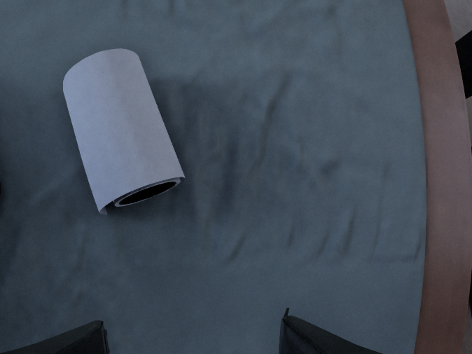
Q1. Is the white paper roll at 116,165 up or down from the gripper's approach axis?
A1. up

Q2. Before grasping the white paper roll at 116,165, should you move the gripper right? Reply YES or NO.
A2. NO

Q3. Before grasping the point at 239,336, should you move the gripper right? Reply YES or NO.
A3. YES

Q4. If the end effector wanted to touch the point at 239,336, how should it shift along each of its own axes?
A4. 1.8 cm right; 3.2 cm down; 4.5 cm forward

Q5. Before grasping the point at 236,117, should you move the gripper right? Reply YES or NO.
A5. YES

